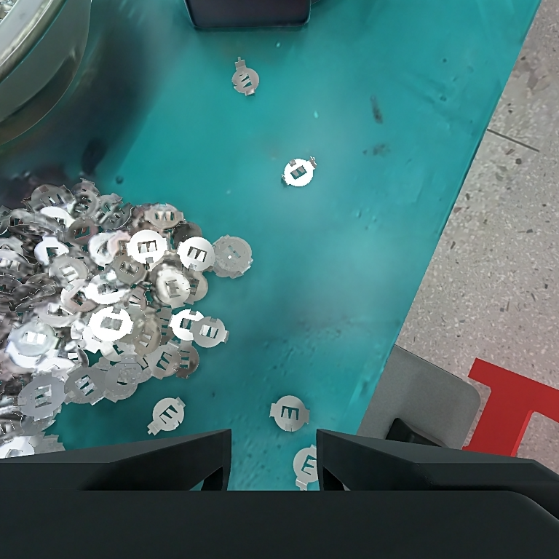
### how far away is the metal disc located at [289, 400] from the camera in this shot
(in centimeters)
14.6 centimeters

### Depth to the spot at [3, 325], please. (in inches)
5.4 inches

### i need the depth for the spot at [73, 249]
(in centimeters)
14.9 centimeters

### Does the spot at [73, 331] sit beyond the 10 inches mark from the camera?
Nope

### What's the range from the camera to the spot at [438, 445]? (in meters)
0.568 meters

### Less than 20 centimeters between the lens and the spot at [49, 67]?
Yep

